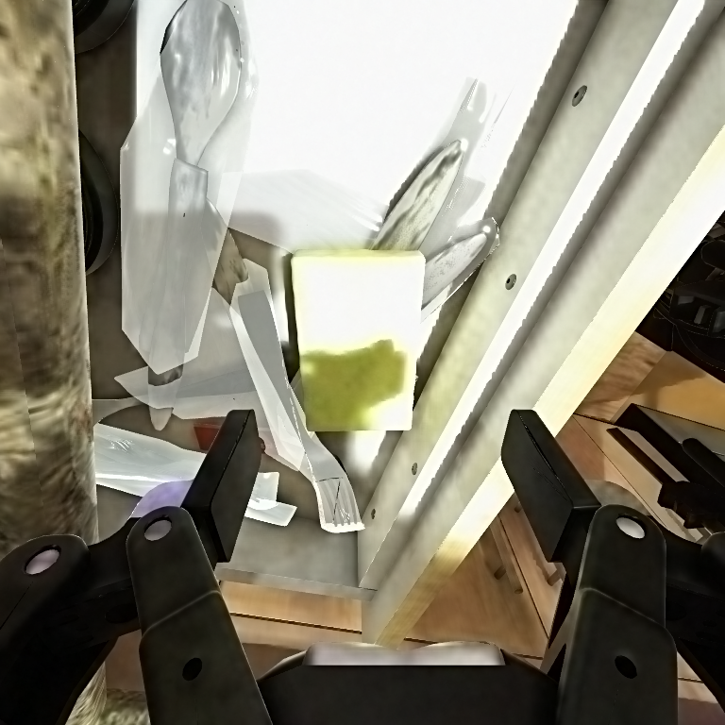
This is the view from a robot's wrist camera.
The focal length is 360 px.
Depth ordering question: the point at x=14, y=36 in front of the plastic fork at pixel x=281, y=416 relative to the camera? Return JSON.
Answer:
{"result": true}
Calculate the distance from the plastic wrapped utensils at pixel x=429, y=216 to the plastic fork at pixel x=281, y=416. (in inches) Round it. Return JSON.
Answer:
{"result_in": 6}
Judge whether the wrapped spoon at pixel x=192, y=177 lies more than 5 inches away from the camera. Return JSON.
Answer:
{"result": true}
Estimate how far from the lens the point at x=446, y=398 is. (in inches) Round it. Return JSON.
Answer:
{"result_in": 8}
Which sits further from the lens, the point at x=45, y=345 or the plastic wrapped utensils at pixel x=429, y=216? Return JSON.
Answer:
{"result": "plastic wrapped utensils at pixel x=429, y=216"}
